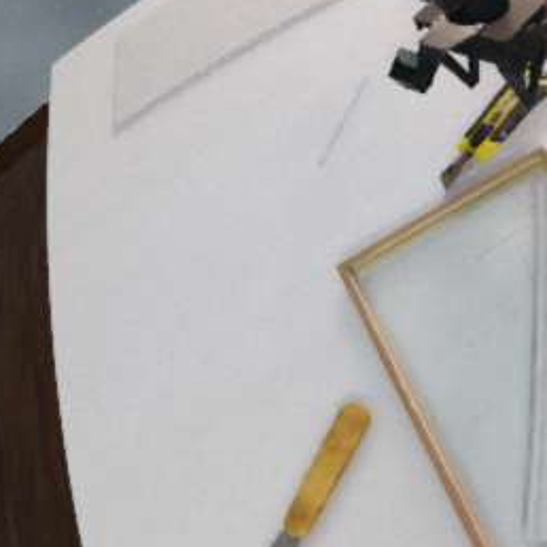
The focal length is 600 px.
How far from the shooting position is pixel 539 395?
38.4cm

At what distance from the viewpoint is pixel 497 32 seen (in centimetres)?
42.7

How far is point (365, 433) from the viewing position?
44.4 centimetres

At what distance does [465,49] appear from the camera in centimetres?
46.5

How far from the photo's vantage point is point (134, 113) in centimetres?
90.8

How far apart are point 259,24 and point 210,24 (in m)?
0.126

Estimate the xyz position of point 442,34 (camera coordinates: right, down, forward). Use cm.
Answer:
(13.1, -19.6, 45.1)

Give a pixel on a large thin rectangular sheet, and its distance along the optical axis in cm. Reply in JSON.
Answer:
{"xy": [155, 58], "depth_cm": 99.1}

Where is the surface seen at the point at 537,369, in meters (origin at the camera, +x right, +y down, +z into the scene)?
(0.187, 0.068, 0.395)

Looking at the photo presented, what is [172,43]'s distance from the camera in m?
0.993

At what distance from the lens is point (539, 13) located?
425 millimetres

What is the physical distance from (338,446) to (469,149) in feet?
0.983

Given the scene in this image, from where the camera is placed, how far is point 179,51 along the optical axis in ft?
3.145
